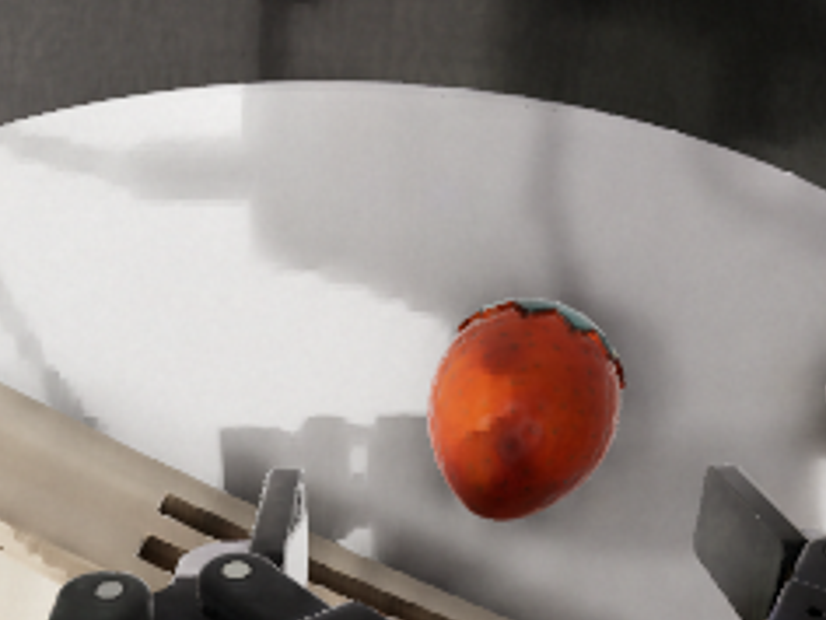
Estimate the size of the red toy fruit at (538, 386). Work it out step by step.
True size ≈ 4.7 cm
Edge pixels: (444, 481), (598, 327)
Size in pixels = √((598 − 444)² + (481 − 327)²) = 218 px
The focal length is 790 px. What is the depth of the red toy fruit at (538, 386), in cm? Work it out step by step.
Depth = focal length × true size / size in pixels = 790 × 4.7 / 218 = 17.0 cm
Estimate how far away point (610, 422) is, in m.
0.162
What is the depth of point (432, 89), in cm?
16.6
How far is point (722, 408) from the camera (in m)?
0.197
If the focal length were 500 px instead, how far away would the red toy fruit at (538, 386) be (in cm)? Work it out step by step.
Depth = focal length × true size / size in pixels = 500 × 4.7 / 218 = 10.8 cm
